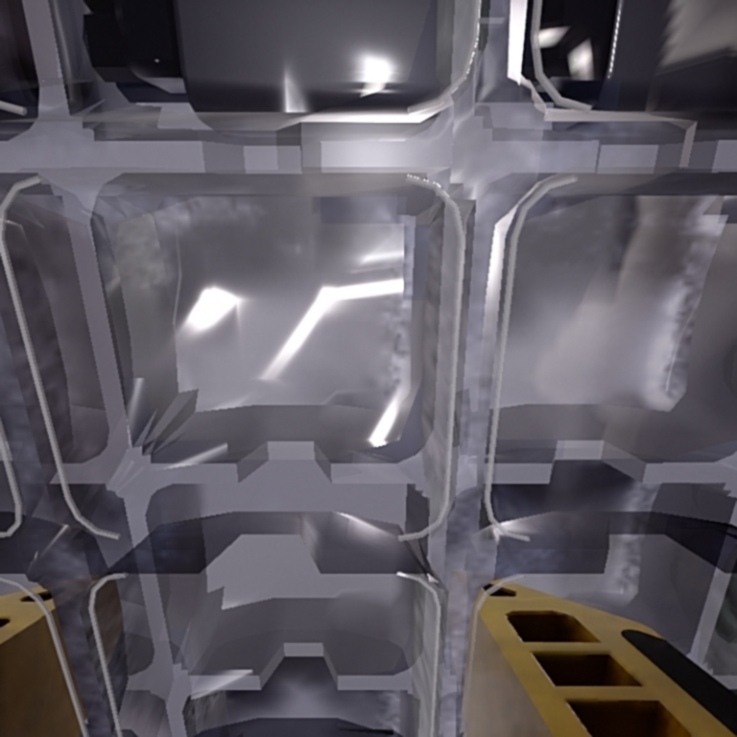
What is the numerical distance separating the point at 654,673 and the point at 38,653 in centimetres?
9.2

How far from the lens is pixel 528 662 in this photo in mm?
66

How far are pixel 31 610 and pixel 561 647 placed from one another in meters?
0.086

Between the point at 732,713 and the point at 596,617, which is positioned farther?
the point at 596,617

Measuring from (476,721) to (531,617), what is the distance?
0.066 ft

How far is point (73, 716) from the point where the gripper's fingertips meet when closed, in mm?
42

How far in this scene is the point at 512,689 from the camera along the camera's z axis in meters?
0.065

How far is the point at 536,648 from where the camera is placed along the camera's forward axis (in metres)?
0.070

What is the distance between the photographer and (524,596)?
0.088m

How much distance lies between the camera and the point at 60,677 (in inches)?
3.39

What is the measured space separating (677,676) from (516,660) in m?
0.020

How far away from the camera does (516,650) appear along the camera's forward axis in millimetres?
69

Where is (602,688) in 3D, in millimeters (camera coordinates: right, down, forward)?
(29, 39, 61)

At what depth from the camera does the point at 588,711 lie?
5.8 cm

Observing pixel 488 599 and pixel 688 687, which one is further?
pixel 488 599

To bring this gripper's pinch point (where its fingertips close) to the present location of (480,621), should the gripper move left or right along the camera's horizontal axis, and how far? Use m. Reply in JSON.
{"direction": "right", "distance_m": 0.035}

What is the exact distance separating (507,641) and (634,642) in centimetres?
1.9

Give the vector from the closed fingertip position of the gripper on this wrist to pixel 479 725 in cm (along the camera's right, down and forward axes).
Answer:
(3.6, 1.0, -2.3)

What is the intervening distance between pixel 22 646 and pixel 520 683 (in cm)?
7.4

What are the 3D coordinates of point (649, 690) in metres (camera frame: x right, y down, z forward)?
(0.034, 0.039, 0.060)

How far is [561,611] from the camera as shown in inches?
3.22

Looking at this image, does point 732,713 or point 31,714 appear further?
point 31,714

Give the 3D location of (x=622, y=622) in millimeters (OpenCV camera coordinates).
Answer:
(40, 40, 78)

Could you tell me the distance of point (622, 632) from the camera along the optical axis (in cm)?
7.5
